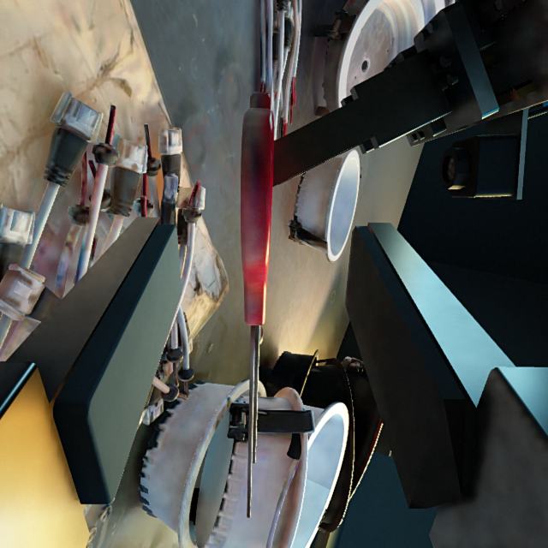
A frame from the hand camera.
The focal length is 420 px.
How far is the white wire seen at (79, 115) displaced vertically from the end effector's aim, in the end effector frame, in inches? Number only. Count up as positive.
0.4
How far ahead of your fingertips is the white round container seen at (330, 185), counting only the way the gripper faces, in inches? Number only.
13.4
Under 2 inches from my fingertips to the wire seen at (106, 150)?
Nope
What's the fingertip-to-target distance if the target is the red handled scissors seen at (258, 213), in inches? Number only.
0.9
